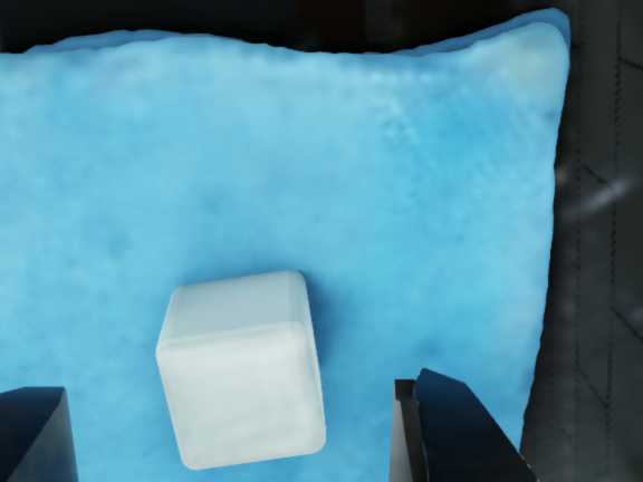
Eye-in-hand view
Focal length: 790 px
Query: From this photo, how wide is the block?
[a] 2.5 centimeters [b] 5.2 centimeters
Result: [a] 2.5 centimeters
